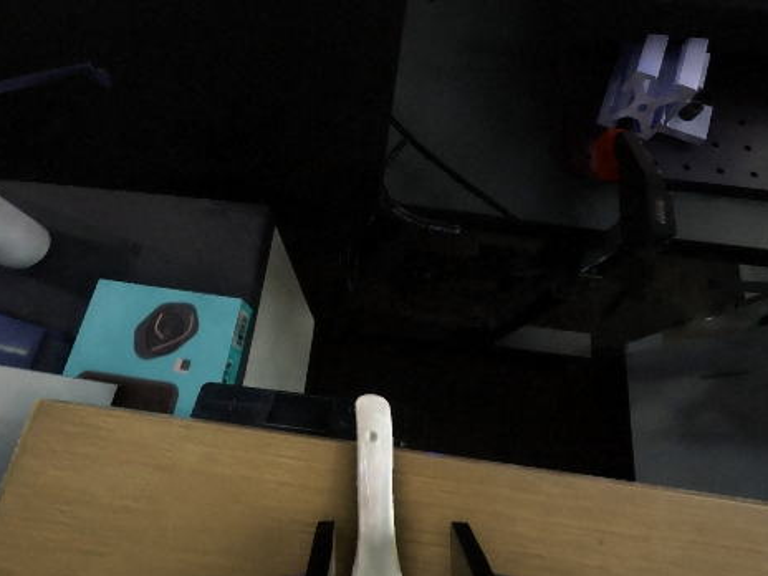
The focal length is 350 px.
Is point (709, 154) leftward or rightward of the gripper?
=> Right.
In 3D, how far are the fingertips from point (209, 429)? In centimeters, please.
=> 9.7 cm.
how much do we shift the wrist sideways to center the fingers on point (692, 126)
In centimeters, please.
=> Right by 24.3 cm.
